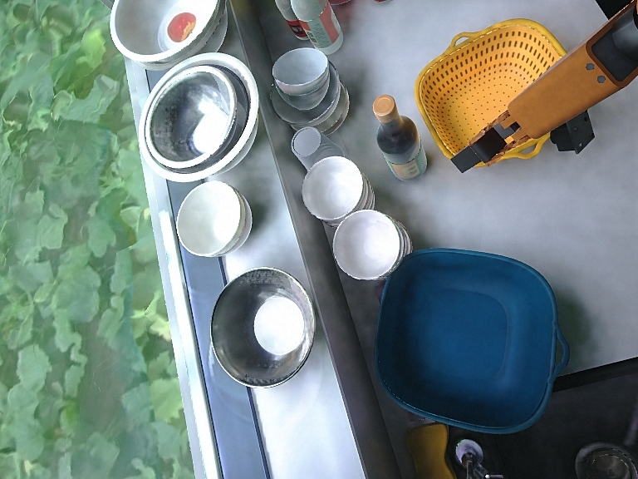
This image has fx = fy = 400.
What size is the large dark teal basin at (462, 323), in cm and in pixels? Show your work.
True size: about 25.8 cm
Edges: (455, 426), (490, 253)
Apparent size = sqrt((490 - 455)^2 + (426 - 253)^2) = 177 px
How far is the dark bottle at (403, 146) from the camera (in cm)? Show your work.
True size: about 6.4 cm
Edges: (383, 156), (420, 139)
Apparent size = sqrt((420 - 383)^2 + (156 - 139)^2) = 41 px
Distance = focal length * true size / apparent size = 400 * 6.4 / 41 = 62.4 cm
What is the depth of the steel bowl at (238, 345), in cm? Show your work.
True size: about 16.9 cm
Edges: (262, 267), (262, 388)
Apparent size = 388 - 267 = 121 px
Distance = focal length * true size / apparent size = 400 * 16.9 / 121 = 55.9 cm
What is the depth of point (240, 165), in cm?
70.3
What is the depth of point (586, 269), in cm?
63.8
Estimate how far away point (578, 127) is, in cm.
34.5
